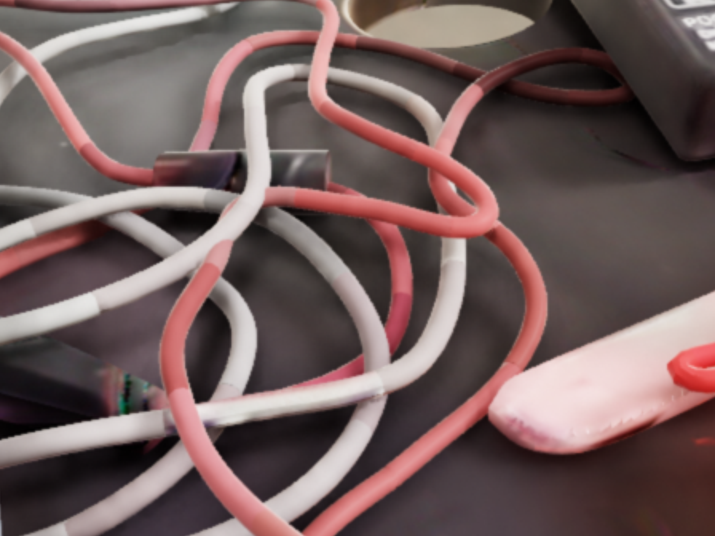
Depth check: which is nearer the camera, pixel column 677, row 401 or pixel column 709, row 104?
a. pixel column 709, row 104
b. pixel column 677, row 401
b. pixel column 677, row 401

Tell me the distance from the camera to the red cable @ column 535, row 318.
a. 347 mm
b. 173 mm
b. 173 mm

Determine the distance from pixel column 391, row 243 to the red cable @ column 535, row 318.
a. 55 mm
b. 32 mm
b. 32 mm

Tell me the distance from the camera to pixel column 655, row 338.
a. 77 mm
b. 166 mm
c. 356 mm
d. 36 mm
b. 166 mm

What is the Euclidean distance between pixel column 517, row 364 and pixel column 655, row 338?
22 mm

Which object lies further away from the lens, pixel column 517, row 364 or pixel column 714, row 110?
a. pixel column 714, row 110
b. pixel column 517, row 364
a. pixel column 714, row 110

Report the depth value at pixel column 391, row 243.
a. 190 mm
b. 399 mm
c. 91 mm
a. 190 mm

